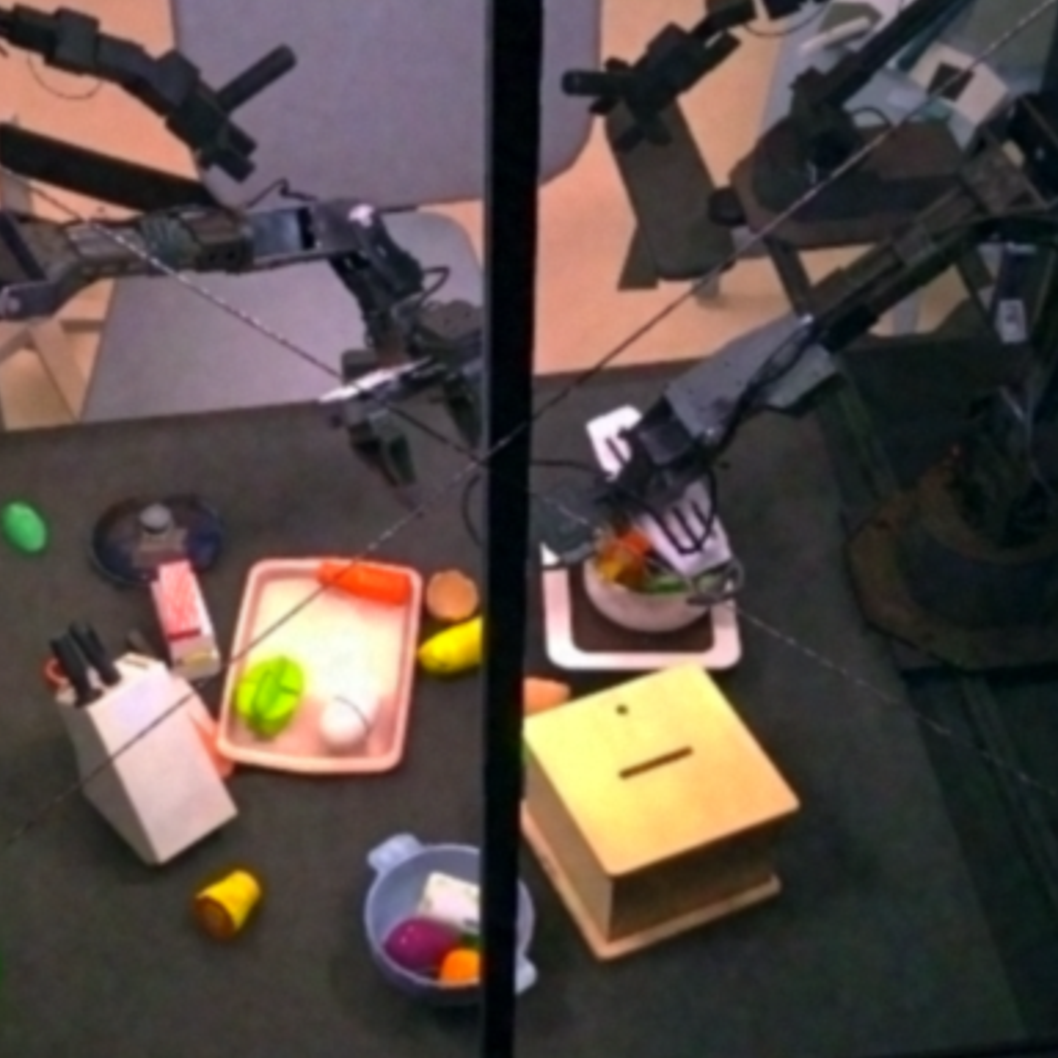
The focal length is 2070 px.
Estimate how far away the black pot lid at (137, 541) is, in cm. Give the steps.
Physical size ≈ 12.1 cm
Endpoints: (91, 554), (223, 518)
Apparent size = √((223 − 91)² + (554 − 518)²) = 137 px
Distance from the camera = focal length × physical size / apparent size = 2070 × 12.1 / 137 = 182.8 cm
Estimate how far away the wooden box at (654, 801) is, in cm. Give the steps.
Physical size ≈ 18.3 cm
Endpoints: (609, 688), (703, 925)
Apparent size = √((703 − 609)² + (925 − 688)²) = 255 px
Distance from the camera = focal length × physical size / apparent size = 2070 × 18.3 / 255 = 148.6 cm
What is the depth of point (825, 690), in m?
1.660
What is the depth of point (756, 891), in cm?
151.9
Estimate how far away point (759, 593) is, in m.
1.736
